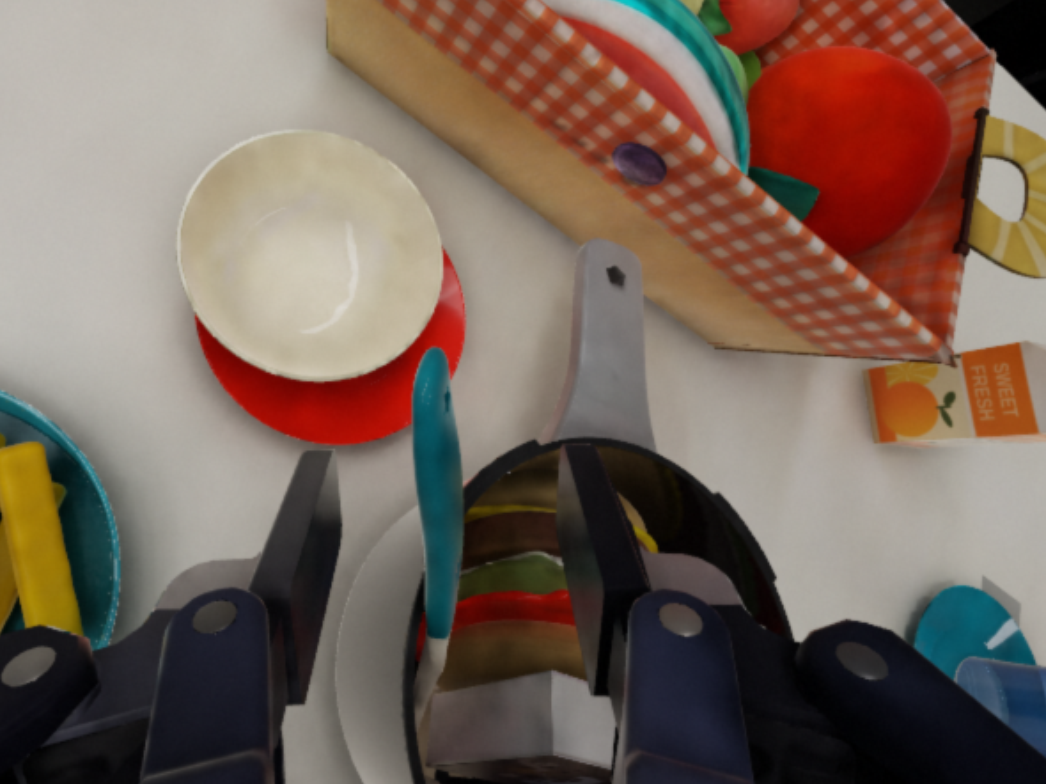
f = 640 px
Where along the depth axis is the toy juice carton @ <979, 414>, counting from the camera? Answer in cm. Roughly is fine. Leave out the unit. 29
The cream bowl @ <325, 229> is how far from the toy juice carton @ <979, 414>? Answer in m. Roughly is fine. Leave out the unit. 0.30
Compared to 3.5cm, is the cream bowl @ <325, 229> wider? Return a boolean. true
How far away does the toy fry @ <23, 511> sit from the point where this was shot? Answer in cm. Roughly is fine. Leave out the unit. 16
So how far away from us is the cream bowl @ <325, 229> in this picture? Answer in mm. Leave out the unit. 235
